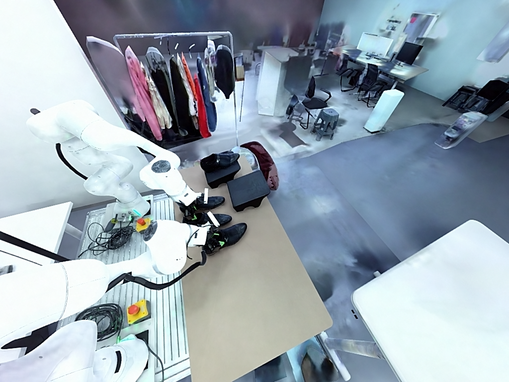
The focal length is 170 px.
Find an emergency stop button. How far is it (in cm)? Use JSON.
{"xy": [135, 317], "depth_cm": 79.2}
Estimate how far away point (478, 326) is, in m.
0.764
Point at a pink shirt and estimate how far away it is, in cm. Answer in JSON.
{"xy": [138, 74], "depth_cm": 137.1}
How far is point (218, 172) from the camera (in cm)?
118.6
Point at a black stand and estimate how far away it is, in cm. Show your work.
Pixel: (252, 193)
Edge pixels: (230, 199), (267, 184)
Apparent span = sqrt((267 - 230)**2 + (199 - 184)**2) = 40 px
Real span ~ 25.2 cm
Distance = focal length * real span / apparent span = 170 * 25.2 / 40 = 107.1 cm
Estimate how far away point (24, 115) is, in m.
1.341
